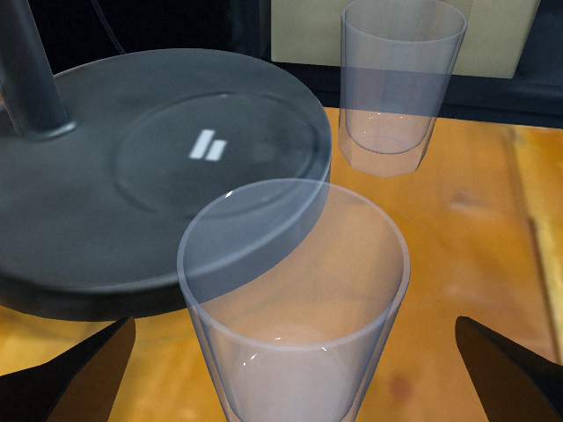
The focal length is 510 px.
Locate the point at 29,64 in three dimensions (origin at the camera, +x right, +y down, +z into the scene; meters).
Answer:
(-0.101, -0.059, 0.204)

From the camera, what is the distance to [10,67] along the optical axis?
0.202 m

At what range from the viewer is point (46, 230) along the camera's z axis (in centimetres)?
18.6

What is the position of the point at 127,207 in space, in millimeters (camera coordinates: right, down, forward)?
(-58, -1, 192)

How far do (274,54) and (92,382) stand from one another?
28.2 centimetres

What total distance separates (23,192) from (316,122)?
0.404ft

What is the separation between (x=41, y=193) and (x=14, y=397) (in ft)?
0.451

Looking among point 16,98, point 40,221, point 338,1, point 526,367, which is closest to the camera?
point 526,367

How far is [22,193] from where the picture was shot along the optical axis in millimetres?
200

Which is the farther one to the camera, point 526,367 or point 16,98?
point 16,98

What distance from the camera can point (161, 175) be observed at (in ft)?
0.665

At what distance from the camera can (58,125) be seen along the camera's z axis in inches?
8.92

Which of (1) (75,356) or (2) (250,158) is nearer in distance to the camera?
(1) (75,356)

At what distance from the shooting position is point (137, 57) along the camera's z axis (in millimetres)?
270

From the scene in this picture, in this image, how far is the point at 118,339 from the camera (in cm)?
10.5

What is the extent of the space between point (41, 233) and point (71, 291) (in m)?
0.030

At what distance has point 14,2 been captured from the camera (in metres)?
0.190
